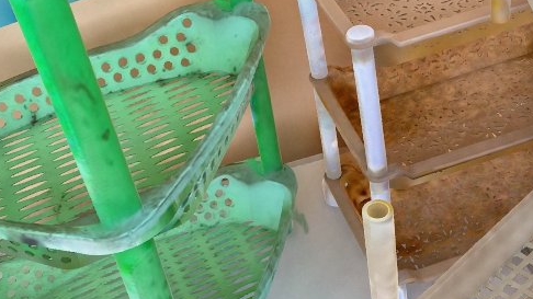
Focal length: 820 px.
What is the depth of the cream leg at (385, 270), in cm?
55.6
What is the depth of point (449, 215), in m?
0.93
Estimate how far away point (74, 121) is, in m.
0.51
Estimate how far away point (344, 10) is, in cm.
78.1
